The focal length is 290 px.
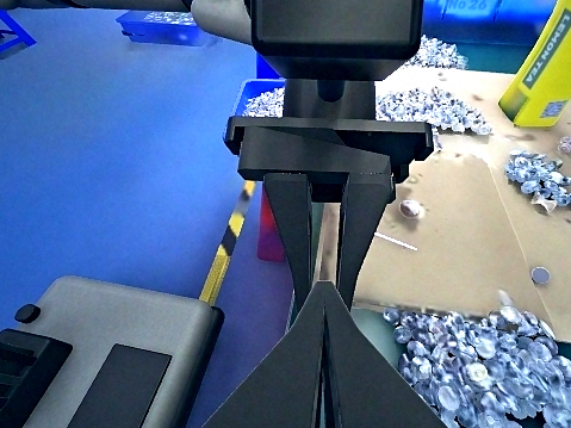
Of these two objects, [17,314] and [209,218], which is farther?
[209,218]

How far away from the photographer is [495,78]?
0.405m

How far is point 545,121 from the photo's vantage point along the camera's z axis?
32.6cm

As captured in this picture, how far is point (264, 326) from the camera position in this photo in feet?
3.291

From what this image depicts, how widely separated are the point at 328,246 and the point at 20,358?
746mm

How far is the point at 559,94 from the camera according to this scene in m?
0.294

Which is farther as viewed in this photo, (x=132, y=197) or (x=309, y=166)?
(x=132, y=197)

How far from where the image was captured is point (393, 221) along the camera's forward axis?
276mm

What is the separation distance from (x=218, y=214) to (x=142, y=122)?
2.678ft

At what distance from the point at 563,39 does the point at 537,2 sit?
30.4 centimetres

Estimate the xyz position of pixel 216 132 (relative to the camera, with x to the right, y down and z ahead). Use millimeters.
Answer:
(-351, -462, 1529)

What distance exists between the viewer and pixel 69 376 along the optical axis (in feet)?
2.646

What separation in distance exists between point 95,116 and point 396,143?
198.0 centimetres

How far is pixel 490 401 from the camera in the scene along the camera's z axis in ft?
0.631

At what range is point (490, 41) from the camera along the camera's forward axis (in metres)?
0.475

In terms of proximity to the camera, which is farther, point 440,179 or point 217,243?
point 217,243

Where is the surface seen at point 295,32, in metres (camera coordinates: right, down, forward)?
(0.003, -0.043, 0.060)
